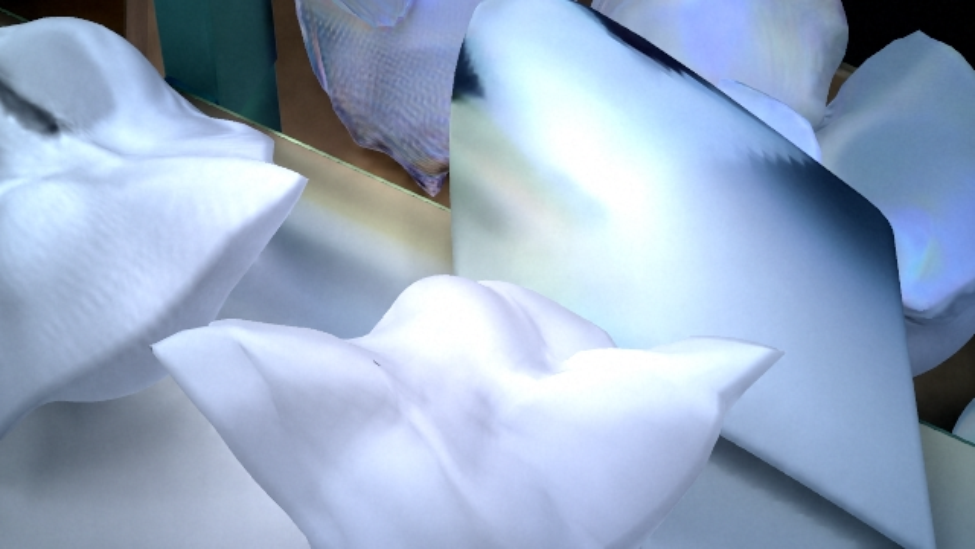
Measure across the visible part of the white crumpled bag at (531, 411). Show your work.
True size ≈ 21.6 cm
Endpoints: (201, 411), (727, 411)
Size in the image = 727 − 201 = 526 px
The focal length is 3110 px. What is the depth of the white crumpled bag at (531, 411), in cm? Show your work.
Distance = focal length × true size ÷ size in the image = 3110 × 21.6 ÷ 526 = 127.7 cm
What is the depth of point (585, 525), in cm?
131.1
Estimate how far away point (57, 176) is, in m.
1.366
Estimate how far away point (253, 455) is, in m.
1.294
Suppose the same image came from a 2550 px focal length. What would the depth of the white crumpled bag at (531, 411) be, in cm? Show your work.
Distance = focal length × true size ÷ size in the image = 2550 × 21.6 ÷ 526 = 104.7 cm
